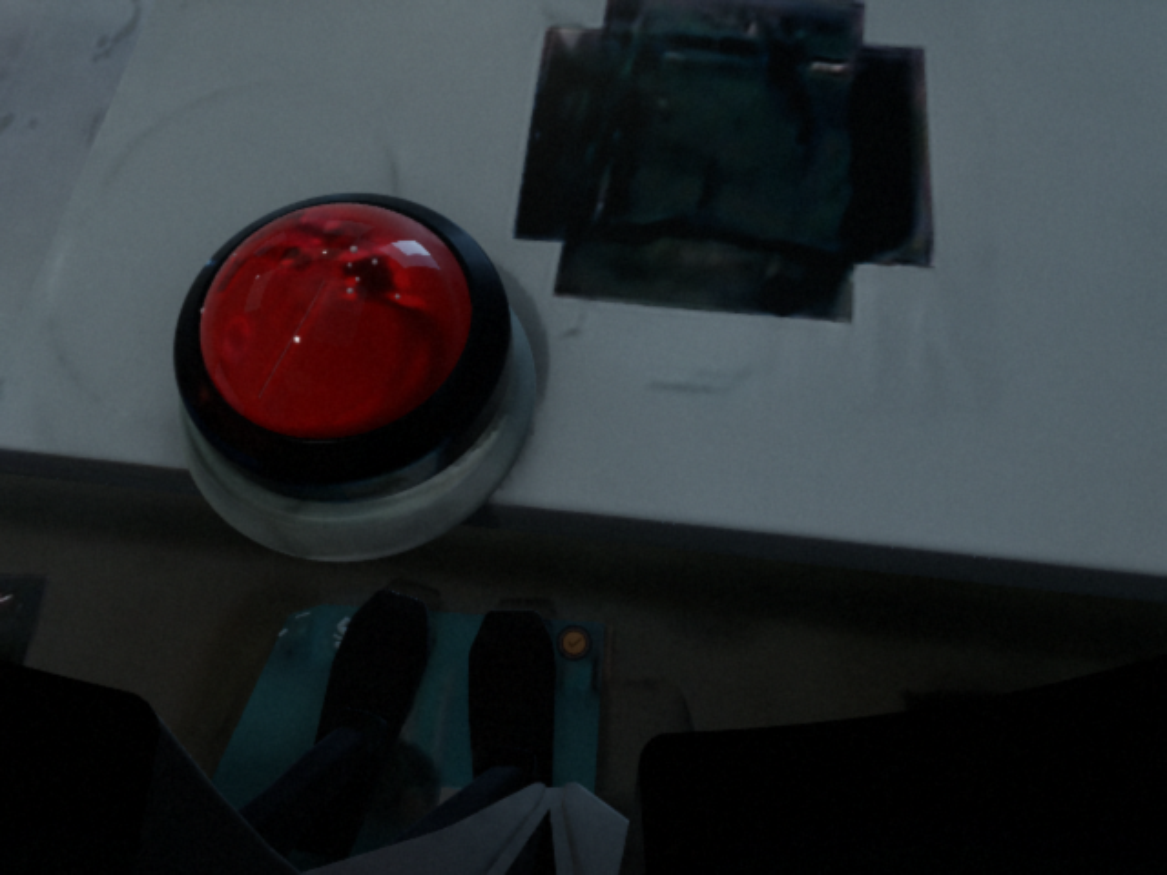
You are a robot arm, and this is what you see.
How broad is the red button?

~11.0 centimetres

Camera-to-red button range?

~27.1 centimetres

